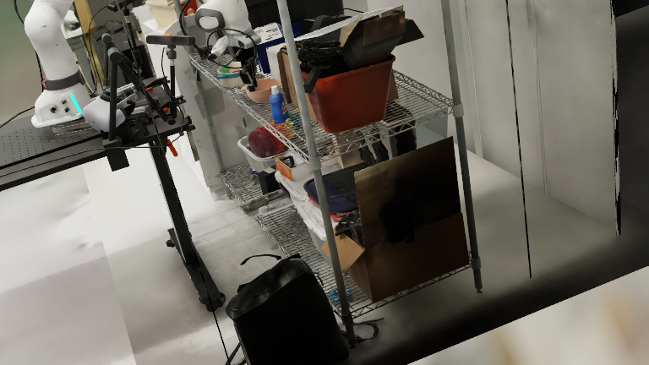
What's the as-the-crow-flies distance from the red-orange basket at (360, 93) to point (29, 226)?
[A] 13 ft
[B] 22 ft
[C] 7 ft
C
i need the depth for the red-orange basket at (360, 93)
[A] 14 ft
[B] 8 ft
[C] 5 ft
B
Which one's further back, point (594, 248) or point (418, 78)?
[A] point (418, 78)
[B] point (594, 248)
A
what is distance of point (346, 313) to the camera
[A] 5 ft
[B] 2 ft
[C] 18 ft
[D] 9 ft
D
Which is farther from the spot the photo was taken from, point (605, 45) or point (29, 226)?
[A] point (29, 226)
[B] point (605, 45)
A
